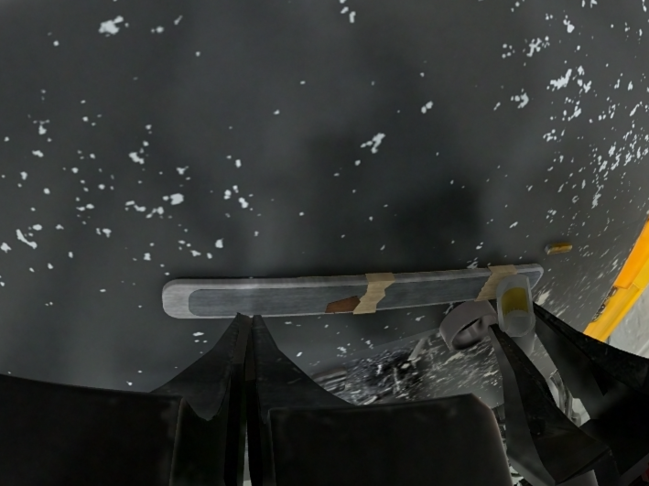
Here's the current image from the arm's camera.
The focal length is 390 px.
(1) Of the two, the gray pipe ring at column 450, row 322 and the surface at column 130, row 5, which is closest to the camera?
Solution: The surface at column 130, row 5
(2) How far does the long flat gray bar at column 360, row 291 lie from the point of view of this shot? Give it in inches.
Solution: 6.5 inches
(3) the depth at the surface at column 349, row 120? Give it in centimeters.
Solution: 11.8 centimeters
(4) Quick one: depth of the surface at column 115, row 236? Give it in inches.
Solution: 4.8 inches
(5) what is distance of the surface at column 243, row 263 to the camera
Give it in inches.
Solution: 5.7 inches
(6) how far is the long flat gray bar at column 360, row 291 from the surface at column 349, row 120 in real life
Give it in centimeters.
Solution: 7.5 centimeters
